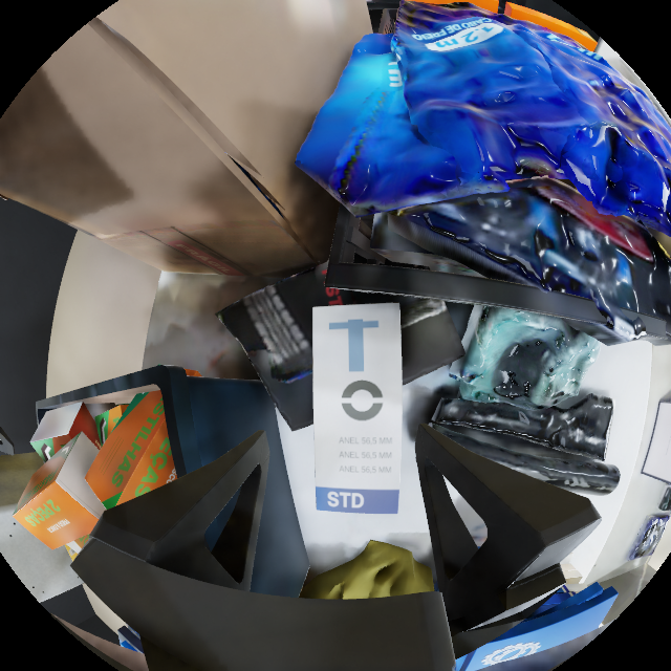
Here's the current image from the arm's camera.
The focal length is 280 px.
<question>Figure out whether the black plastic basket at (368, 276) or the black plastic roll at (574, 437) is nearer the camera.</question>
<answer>the black plastic basket</answer>
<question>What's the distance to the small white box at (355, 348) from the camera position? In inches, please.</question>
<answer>5.9 inches</answer>
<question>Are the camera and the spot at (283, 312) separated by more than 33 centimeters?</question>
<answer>no</answer>
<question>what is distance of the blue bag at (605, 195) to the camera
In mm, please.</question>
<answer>71 millimeters</answer>
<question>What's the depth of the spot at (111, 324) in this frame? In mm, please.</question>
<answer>1295 millimeters</answer>
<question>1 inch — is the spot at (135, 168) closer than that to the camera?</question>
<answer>no</answer>
